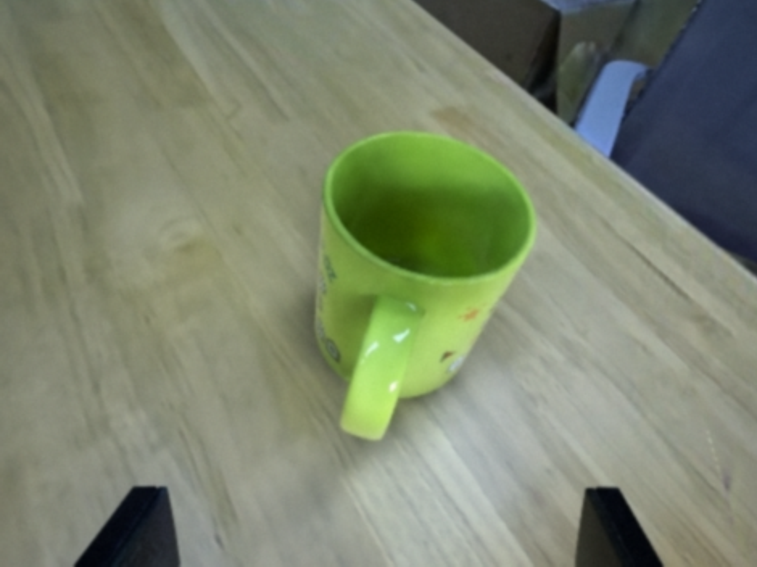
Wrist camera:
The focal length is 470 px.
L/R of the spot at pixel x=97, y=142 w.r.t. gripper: left
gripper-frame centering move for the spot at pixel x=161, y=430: 10.0 centimeters to the left; 4.7 centimeters down
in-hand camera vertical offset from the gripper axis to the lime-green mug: 0.3 centimeters up
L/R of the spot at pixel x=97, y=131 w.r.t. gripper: left
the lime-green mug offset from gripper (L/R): 0.6 centimeters to the right
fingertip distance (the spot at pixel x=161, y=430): 13.4 centimeters
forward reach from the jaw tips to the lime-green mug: 16.7 centimeters
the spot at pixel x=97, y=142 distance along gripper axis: 21.7 centimeters
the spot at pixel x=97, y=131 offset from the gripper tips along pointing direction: 22.6 centimeters
